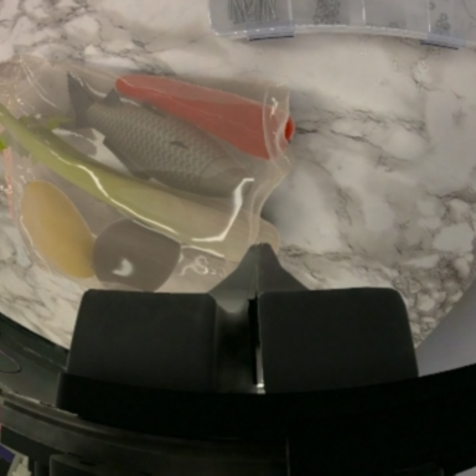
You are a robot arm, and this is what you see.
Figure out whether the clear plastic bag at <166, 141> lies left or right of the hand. left
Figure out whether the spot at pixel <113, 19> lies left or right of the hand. left
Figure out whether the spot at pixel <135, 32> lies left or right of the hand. left
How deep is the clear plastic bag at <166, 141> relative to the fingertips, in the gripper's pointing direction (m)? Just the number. 0.055
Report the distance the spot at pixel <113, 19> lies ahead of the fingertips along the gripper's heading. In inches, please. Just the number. 7.1
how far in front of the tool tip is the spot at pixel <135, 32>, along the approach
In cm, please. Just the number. 17.1
